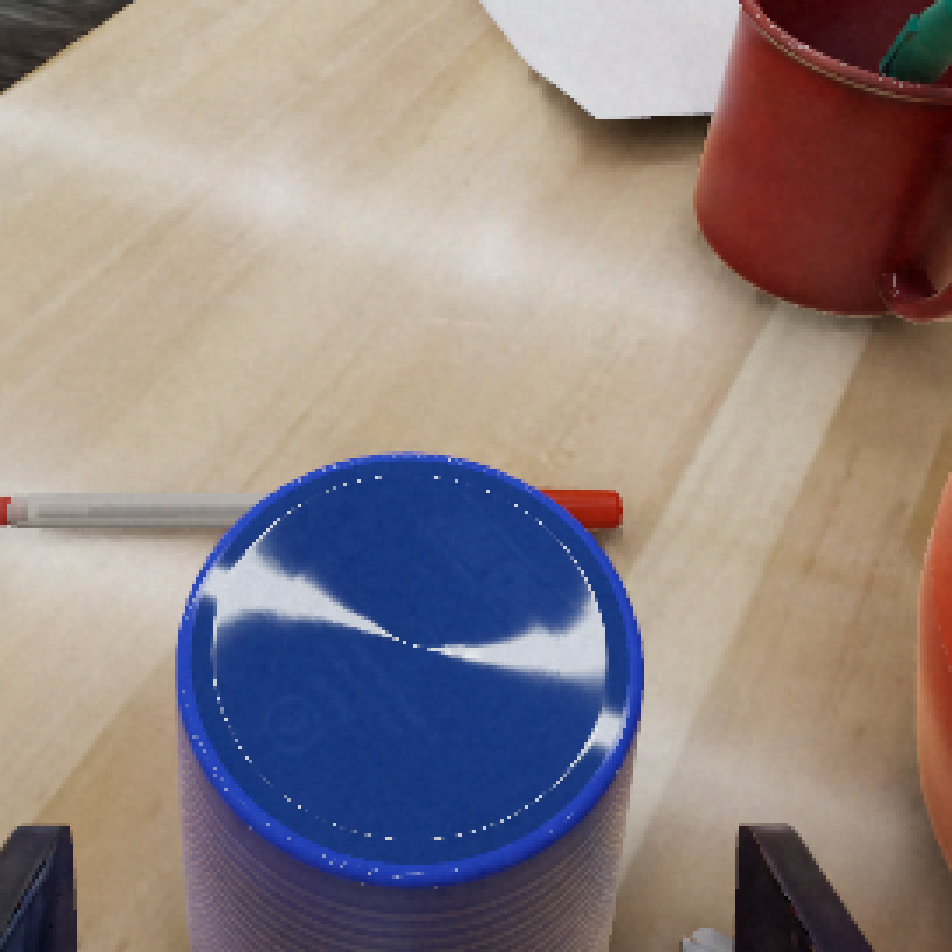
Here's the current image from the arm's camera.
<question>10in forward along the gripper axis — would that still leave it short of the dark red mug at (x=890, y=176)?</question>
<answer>No.</answer>
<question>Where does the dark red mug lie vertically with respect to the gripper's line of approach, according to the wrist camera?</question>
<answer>Up 3.7in.</answer>
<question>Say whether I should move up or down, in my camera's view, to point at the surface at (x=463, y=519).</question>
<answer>Up.</answer>
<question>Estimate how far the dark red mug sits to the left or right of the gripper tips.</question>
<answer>Right 4.7in.</answer>
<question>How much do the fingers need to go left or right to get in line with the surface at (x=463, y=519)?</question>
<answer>Right 0.3in.</answer>
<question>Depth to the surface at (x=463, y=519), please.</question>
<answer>6.6in.</answer>
